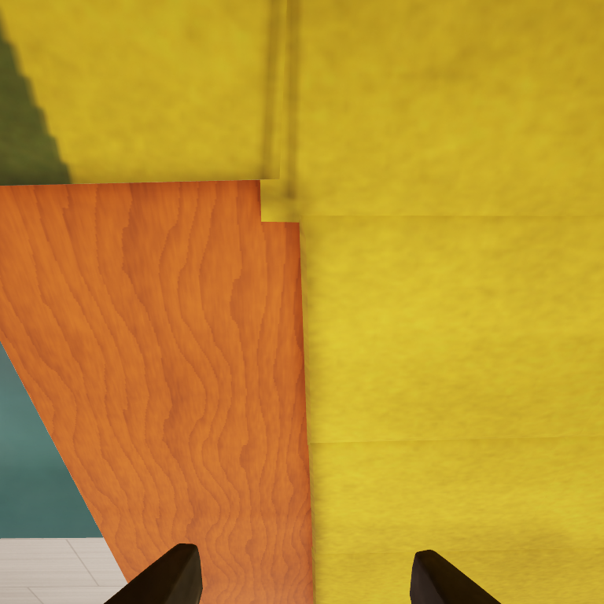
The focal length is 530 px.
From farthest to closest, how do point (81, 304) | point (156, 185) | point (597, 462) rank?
point (597, 462), point (81, 304), point (156, 185)

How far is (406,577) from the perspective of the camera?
0.706 ft

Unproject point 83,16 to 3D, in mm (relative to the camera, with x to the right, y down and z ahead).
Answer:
(-31, -40, 75)

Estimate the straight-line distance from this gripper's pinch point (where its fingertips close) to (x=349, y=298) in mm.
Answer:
51

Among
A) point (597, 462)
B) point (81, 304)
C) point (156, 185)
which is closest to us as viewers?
point (156, 185)

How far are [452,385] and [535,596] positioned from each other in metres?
0.158

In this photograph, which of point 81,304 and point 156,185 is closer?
point 156,185

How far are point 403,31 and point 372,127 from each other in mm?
15

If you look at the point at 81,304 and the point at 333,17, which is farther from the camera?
the point at 81,304

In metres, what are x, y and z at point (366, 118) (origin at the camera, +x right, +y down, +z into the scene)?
(0.010, -0.030, 0.086)

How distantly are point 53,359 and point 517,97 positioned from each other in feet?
0.381

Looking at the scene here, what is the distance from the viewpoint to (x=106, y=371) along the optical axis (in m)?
0.135

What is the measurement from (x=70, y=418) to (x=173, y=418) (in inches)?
1.12

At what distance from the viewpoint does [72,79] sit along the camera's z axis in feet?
0.267

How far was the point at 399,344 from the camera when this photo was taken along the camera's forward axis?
12.2 cm

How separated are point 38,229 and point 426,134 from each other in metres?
0.076

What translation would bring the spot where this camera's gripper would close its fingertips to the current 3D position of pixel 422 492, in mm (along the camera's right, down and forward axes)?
(36, 14, 75)

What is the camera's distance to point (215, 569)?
0.220 m

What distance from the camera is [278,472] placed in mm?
168

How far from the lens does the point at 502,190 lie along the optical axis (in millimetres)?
95

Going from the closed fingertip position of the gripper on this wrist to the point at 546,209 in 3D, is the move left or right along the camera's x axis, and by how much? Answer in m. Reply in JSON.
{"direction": "right", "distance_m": 0.043}

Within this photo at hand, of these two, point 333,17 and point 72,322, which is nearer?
point 333,17

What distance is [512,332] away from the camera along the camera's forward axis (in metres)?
0.119

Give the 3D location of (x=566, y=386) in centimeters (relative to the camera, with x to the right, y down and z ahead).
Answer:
(6.6, 2.1, 13.3)

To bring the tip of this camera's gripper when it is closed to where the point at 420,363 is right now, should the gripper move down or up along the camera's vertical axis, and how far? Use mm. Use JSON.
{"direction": "up", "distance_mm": 32}

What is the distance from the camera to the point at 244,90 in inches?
3.26

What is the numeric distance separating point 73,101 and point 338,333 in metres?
0.069
